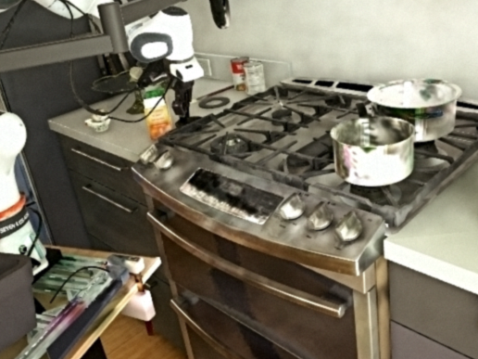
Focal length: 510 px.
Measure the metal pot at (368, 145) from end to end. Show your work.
Real size: about 16.3 cm
Edge pixels: (332, 142), (412, 148)
Apparent size = sqrt((412 - 332)^2 + (148 - 142)^2) = 80 px
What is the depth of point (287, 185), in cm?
112.1
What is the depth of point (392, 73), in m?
1.547
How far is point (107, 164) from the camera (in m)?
1.652
